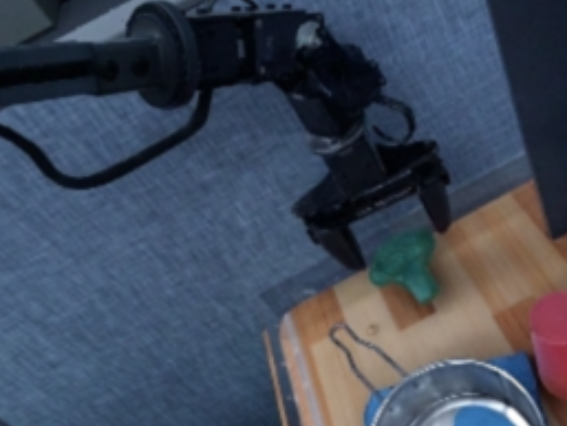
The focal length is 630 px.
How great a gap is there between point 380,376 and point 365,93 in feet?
0.61

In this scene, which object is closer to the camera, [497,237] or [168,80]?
[168,80]

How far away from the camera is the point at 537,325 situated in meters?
0.33

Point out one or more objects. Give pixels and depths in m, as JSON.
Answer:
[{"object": "green broccoli", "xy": [404, 261], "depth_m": 0.421}]

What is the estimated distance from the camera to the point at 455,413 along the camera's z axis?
36.5 centimetres

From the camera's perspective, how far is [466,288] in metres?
0.43

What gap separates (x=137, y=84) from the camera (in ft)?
0.88

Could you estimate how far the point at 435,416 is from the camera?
0.37 m

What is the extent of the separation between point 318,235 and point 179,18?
178 mm

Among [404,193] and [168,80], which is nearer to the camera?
[168,80]

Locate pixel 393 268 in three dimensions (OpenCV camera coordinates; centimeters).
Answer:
(7.4, 3.6, 42.0)

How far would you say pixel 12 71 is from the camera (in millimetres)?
242

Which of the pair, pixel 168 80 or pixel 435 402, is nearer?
pixel 168 80

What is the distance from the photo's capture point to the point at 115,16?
39.5 centimetres

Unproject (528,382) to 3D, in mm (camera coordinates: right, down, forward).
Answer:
(141, 97, 357)

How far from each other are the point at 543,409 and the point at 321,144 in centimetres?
19.6

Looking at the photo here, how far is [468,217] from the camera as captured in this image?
0.47 metres

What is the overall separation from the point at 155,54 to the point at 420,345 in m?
0.26
